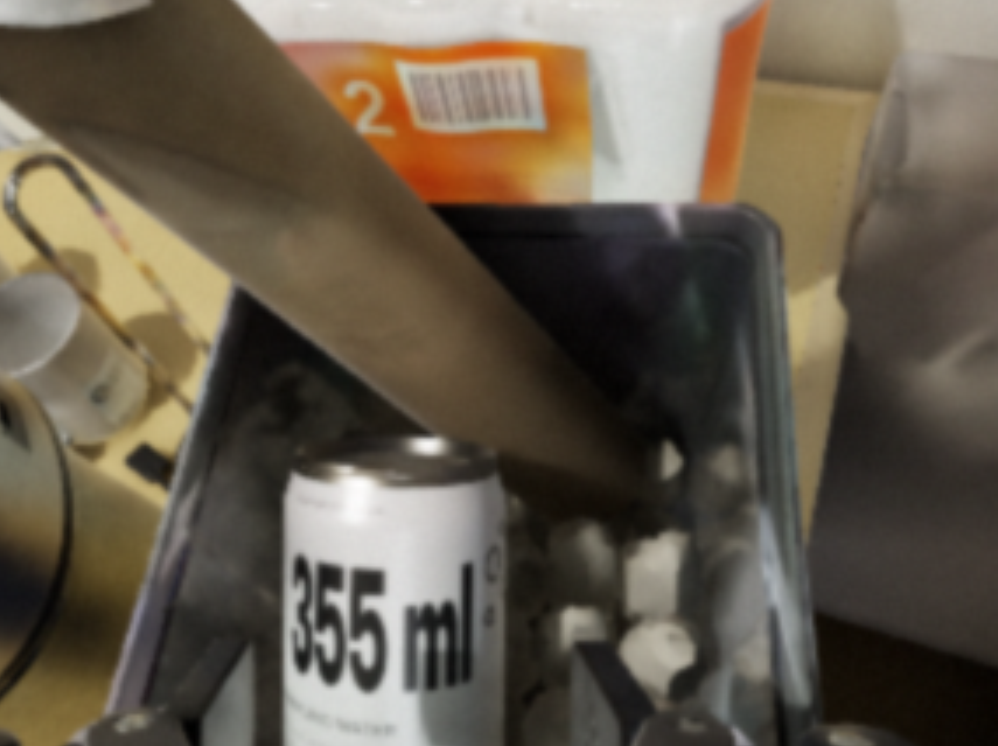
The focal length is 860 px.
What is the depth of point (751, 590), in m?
0.206
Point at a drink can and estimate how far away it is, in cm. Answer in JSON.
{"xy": [421, 712], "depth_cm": 20.1}
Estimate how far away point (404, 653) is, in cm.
19.9
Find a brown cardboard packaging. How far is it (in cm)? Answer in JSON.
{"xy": [103, 22], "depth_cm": 14.7}
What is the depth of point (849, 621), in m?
0.787
